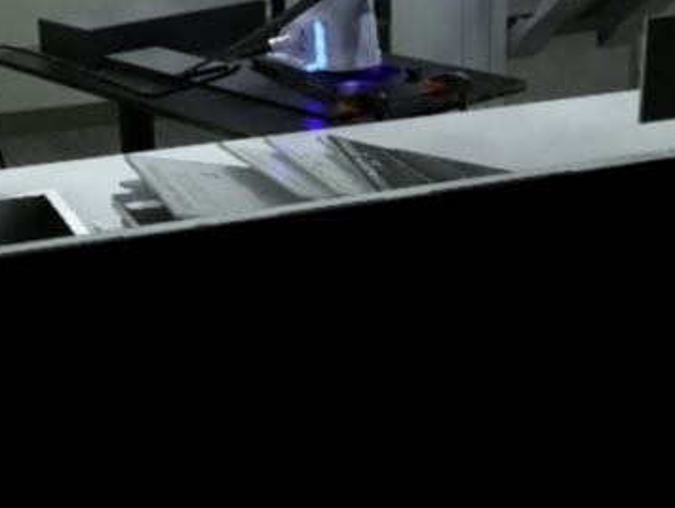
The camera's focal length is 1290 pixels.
Can you tell me which is farther away, the spot at pixel (575, 86) or the spot at pixel (299, 299)?
=> The spot at pixel (575, 86) is further away.
Can you measure the spot at pixel (453, 339) to the spot at pixel (472, 282) (feet)?
=> roughly 0.2 feet
Tell me how far it is between the spot at pixel (80, 354) and the spot at pixel (204, 328). (in feet)
=> About 0.4 feet, straight-line.
